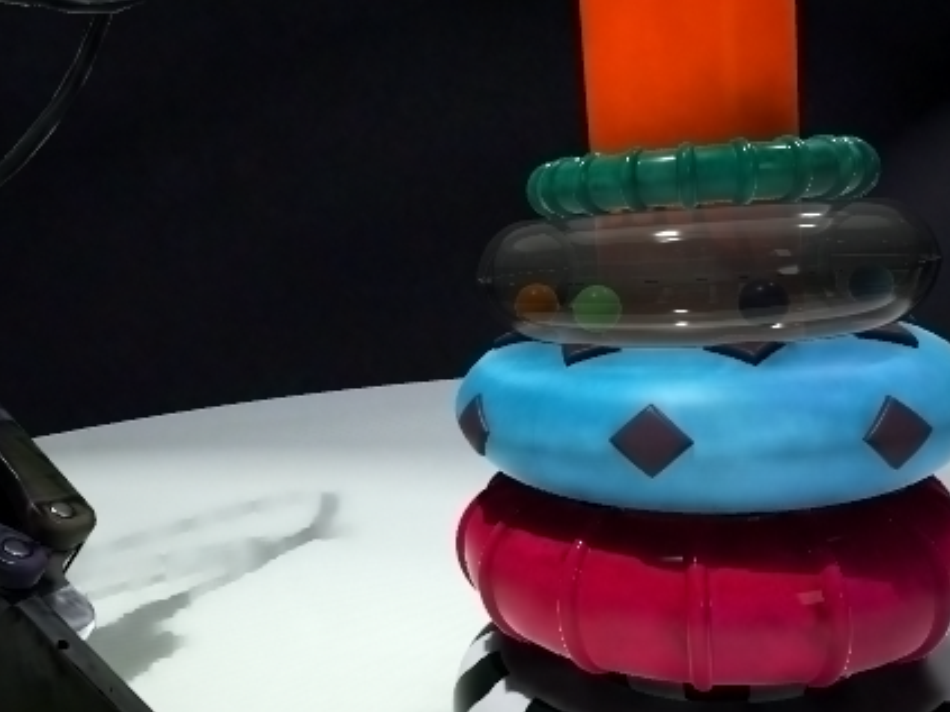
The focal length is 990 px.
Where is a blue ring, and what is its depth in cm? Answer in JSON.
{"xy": [906, 385], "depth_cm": 15.2}
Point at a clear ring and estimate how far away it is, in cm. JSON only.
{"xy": [654, 293], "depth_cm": 15.2}
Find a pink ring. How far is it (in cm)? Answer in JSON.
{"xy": [793, 609], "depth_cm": 14.7}
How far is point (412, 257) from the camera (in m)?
1.436
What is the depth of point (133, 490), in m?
0.475
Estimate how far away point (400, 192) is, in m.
1.424
